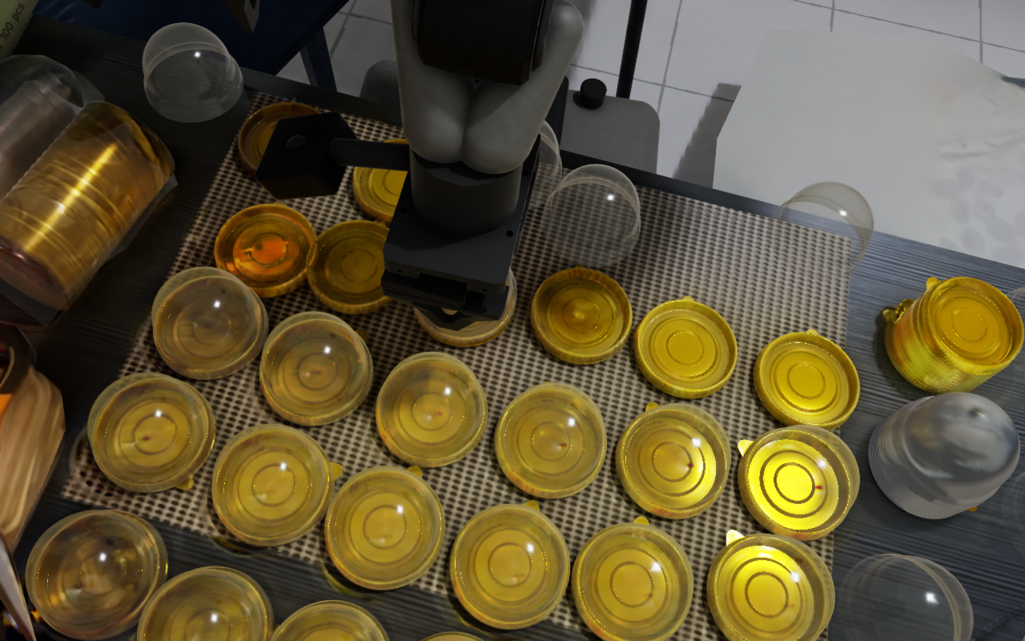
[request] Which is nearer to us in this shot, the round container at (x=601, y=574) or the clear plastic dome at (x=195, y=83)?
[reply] The round container, it seems.
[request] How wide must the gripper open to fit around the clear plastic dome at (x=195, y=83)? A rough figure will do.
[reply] That'd be about 0.07 m.
